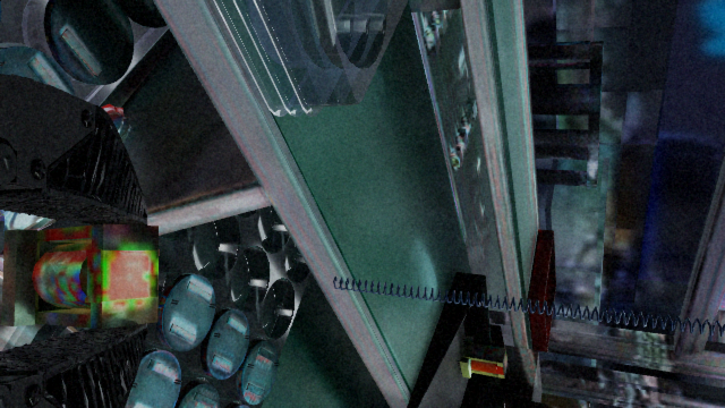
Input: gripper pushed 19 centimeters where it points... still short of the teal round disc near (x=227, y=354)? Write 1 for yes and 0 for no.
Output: 1
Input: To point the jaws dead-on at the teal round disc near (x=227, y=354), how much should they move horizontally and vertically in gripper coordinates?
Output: left 6.6 centimeters; down 7.8 centimeters
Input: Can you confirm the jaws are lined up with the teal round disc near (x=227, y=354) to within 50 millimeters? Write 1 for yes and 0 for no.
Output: 0
